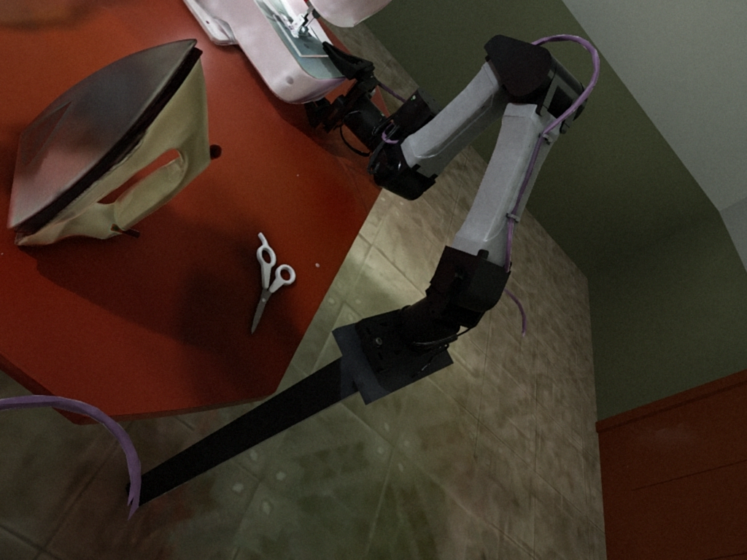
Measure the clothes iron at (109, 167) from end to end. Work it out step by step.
Physical span ≈ 14.7 cm
Endpoints: (91, 74), (123, 233)
Span in the image = √((123 - 91)² + (233 - 74)²) = 162 px
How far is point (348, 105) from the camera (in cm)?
86.3
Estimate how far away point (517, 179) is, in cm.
67.7
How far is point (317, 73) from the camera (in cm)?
81.7
